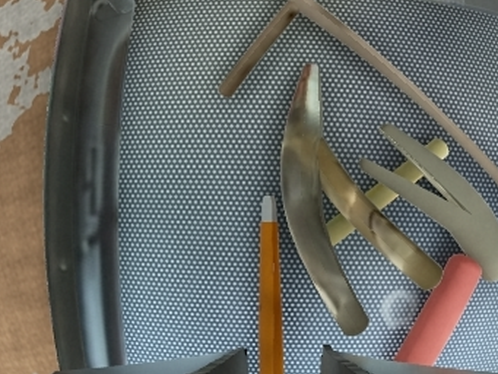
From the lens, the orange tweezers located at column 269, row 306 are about 5.1 inches away.
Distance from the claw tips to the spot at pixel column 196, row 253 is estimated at 2.0 inches.
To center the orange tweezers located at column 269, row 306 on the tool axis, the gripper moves 0.2 inches left and 0.8 inches up.
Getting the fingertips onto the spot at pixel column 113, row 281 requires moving 2.6 inches left, 1.0 inches up and 0.5 inches forward.
